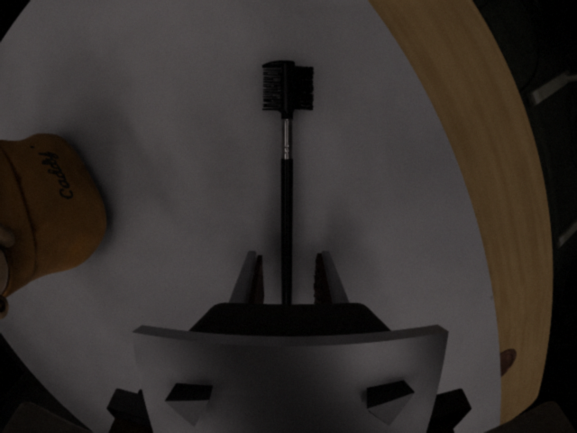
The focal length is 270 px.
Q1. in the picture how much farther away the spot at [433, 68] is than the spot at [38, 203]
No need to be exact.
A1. 2 in

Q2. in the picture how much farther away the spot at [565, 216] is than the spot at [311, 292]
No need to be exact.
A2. 28 in

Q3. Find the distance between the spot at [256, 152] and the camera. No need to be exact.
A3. 5 in

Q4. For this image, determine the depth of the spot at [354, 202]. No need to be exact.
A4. 5 in

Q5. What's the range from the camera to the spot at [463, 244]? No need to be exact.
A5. 6 in

